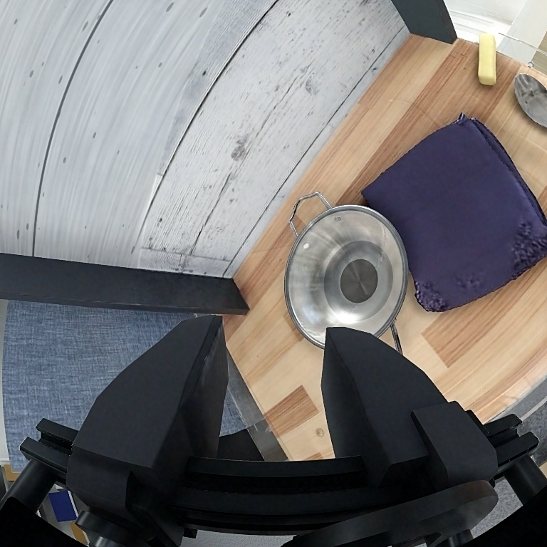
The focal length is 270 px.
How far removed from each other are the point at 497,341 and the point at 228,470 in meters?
0.169

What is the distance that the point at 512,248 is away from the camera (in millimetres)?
113

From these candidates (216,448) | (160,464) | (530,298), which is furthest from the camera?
(530,298)

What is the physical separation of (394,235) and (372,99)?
0.459 feet

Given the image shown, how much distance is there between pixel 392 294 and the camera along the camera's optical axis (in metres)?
0.169

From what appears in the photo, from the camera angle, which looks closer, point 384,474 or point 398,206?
point 384,474

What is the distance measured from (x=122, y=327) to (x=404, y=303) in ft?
0.886

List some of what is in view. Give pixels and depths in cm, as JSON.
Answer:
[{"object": "silver vessel", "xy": [366, 278], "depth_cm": 18.9}, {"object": "spoon", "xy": [521, 95], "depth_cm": 9.9}, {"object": "dark purple cloth", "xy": [463, 246], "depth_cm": 13.8}]

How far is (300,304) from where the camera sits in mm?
206

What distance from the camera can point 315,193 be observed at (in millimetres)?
192

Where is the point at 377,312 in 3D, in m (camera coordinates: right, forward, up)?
(0.072, 0.176, -0.027)

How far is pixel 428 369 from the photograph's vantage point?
0.151 metres

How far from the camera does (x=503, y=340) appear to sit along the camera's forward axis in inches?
4.65

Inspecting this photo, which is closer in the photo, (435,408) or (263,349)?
(435,408)

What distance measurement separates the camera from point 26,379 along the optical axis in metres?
0.147

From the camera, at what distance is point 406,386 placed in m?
0.041

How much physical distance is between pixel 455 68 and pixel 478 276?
0.170 meters

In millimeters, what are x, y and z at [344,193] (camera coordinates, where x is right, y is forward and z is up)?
(58, 210, 66)
